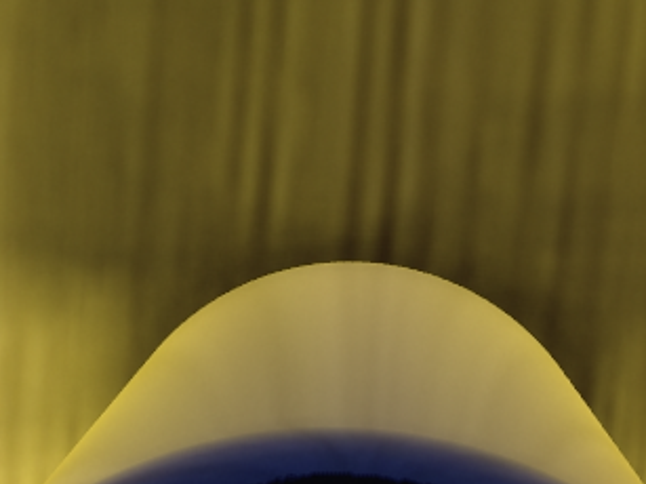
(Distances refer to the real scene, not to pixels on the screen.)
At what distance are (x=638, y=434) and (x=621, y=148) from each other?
0.04m

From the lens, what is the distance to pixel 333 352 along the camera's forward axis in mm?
110

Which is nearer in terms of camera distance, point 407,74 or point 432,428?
point 432,428

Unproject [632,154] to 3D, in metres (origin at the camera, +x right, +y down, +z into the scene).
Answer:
(0.040, -0.011, 0.177)

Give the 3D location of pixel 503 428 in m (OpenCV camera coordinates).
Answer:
(0.012, 0.013, 0.093)

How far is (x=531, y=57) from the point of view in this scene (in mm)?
176

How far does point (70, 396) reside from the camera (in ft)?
0.60

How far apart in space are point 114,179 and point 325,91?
0.098 feet

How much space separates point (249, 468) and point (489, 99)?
0.10m

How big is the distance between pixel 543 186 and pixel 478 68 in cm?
1.7

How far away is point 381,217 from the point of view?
17.9 centimetres

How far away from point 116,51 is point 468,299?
0.186 feet

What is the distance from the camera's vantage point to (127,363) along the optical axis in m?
0.18

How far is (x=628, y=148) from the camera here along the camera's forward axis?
0.18 meters

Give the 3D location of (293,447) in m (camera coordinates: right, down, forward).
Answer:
(-0.002, 0.012, 0.082)

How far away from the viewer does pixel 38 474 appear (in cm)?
18.4

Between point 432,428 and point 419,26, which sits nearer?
point 432,428

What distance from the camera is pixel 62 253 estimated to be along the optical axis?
180mm

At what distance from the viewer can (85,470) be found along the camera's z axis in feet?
0.30
